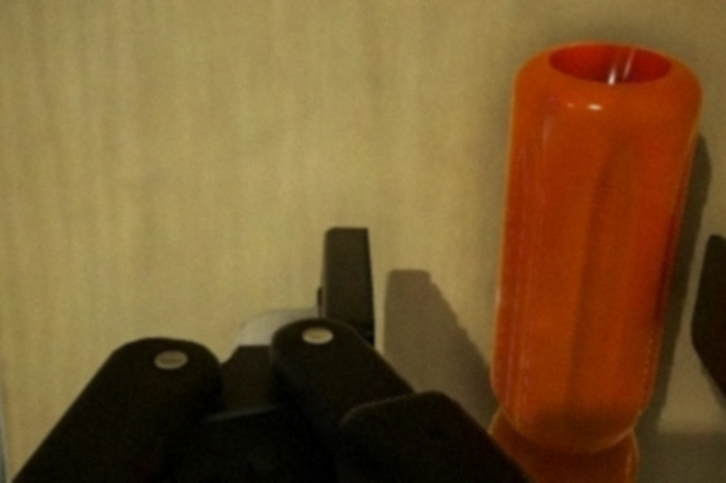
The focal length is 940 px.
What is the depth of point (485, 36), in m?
0.174
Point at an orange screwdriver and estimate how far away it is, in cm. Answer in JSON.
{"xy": [578, 227], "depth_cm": 14.8}
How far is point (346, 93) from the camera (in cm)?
17.9
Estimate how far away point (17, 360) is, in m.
0.204
